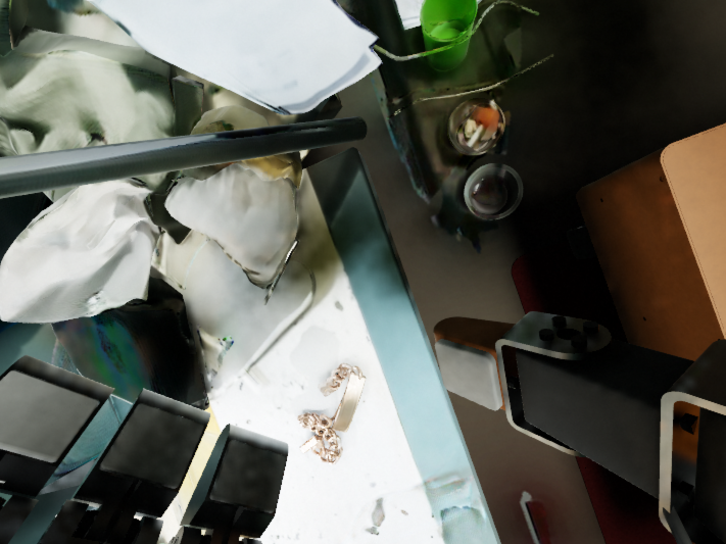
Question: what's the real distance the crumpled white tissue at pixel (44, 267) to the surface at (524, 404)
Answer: approx 22.8 centimetres

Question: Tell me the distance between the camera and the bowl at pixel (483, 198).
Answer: Its depth is about 57.1 centimetres.

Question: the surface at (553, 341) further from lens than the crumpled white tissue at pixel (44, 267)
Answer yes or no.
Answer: No

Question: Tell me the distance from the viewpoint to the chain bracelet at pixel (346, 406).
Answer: I'd say 21.4 centimetres.

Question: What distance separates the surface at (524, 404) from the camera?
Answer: Looks like 10.2 centimetres.

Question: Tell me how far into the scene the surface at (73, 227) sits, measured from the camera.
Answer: I'd say 16.7 centimetres.

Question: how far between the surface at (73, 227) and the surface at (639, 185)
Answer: That's roughly 40.3 centimetres.

